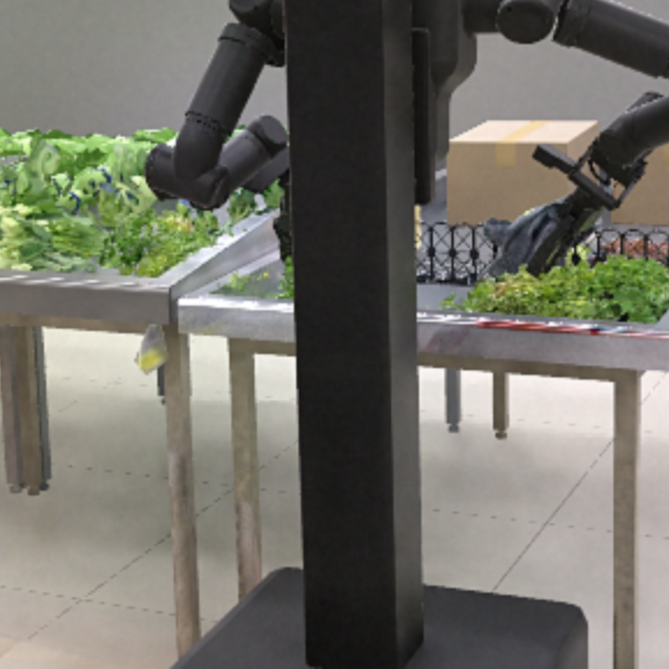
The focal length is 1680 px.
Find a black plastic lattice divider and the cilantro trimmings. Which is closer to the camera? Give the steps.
Black plastic lattice divider: at (422, 276), depth ≈ 334.8 cm
Cilantro trimmings: at (535, 306), depth ≈ 282.6 cm
Comparison: 282.6 < 334.8
Answer: cilantro trimmings
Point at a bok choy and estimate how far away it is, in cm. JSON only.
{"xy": [26, 230], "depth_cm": 339.8}
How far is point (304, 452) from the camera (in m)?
2.57
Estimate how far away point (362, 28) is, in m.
2.40
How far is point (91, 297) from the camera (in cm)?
312.5
